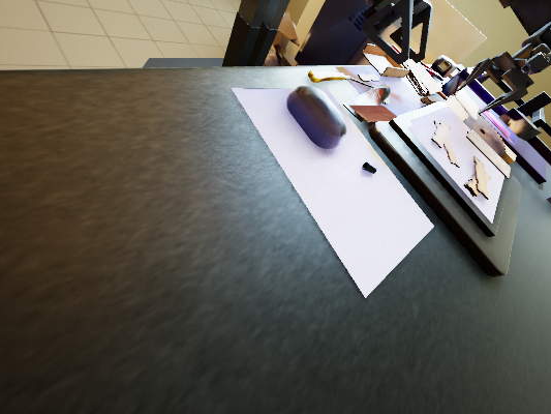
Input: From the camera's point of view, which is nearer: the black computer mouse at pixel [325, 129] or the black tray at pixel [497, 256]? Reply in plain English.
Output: Looking at the black computer mouse at pixel [325, 129] and the black tray at pixel [497, 256], the camera sits closer to the black computer mouse.
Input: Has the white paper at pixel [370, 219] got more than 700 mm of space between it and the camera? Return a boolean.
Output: False
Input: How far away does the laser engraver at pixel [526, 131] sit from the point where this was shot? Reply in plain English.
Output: The z-distance from the camera to the laser engraver at pixel [526, 131] is 695 mm.
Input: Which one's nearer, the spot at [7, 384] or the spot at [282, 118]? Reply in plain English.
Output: Of the spot at [282, 118] and the spot at [7, 384], the one nearer the lens is the spot at [7, 384].
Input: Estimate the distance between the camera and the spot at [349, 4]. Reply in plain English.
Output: The distance from the camera to the spot at [349, 4] is 1306 mm.
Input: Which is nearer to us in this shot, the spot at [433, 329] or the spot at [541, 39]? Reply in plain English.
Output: The nearer to the camera, of the spot at [433, 329] and the spot at [541, 39], is the spot at [433, 329].
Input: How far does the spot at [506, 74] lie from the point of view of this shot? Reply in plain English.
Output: The camera sees the spot at [506, 74] at a depth of 576 mm.
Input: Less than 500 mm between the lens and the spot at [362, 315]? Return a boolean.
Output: True
